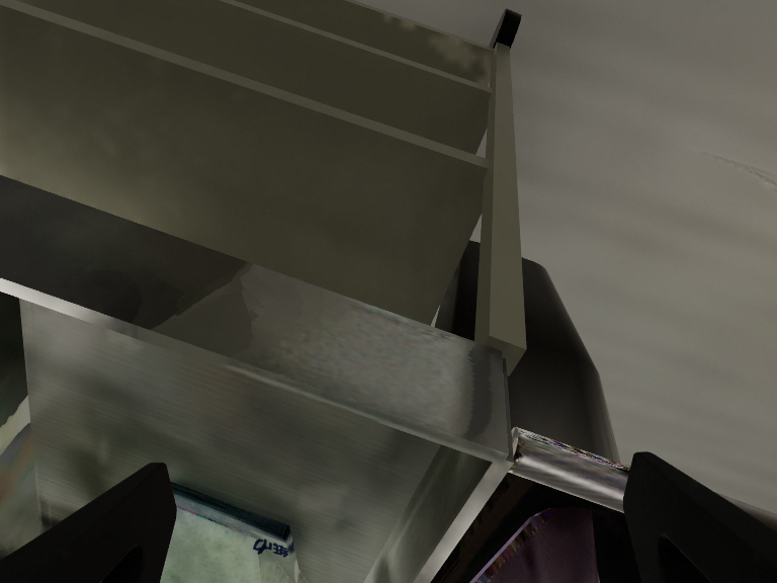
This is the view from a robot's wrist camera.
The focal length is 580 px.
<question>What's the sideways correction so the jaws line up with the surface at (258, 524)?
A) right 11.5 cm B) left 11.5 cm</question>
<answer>B</answer>
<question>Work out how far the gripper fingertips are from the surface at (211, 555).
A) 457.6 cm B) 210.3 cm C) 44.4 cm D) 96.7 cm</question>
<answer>C</answer>
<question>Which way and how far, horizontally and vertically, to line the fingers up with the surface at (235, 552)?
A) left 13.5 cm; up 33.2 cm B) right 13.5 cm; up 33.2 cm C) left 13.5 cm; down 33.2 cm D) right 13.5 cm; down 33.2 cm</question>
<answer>C</answer>
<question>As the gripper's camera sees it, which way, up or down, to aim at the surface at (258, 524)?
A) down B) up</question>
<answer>A</answer>
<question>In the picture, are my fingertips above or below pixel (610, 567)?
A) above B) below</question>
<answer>A</answer>
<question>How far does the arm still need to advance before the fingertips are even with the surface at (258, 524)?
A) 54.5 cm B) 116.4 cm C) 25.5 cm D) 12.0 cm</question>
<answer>C</answer>
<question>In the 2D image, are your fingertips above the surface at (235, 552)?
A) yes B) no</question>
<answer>A</answer>
